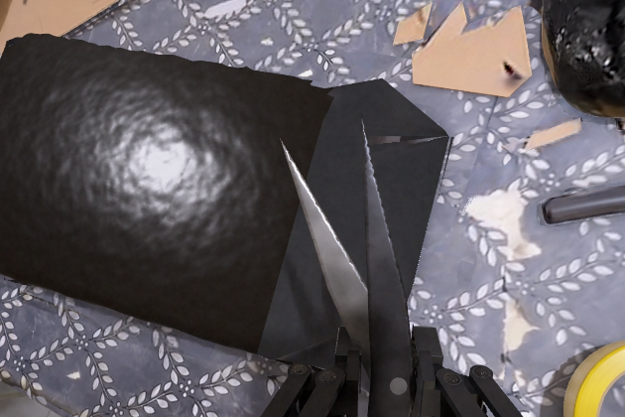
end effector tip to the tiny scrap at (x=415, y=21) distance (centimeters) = 33.2
